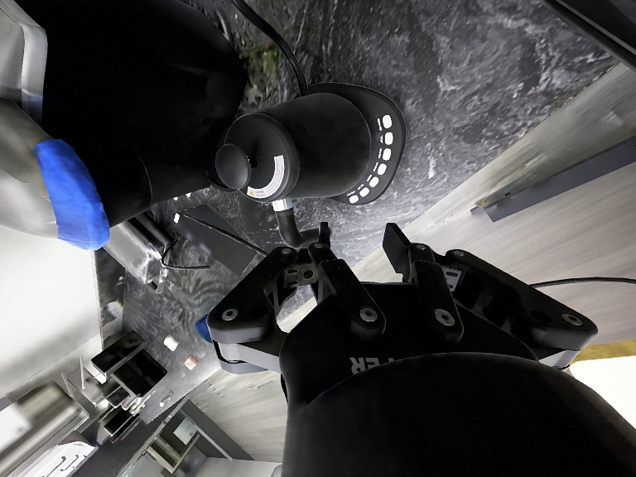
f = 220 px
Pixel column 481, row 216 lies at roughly 1112mm from the camera.
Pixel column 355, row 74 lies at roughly 305mm from the camera.
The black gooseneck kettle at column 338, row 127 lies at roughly 231mm from the camera.
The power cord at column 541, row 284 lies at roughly 415mm from the camera.
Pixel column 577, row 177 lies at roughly 829mm from the camera.
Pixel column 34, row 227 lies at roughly 203mm from the camera.
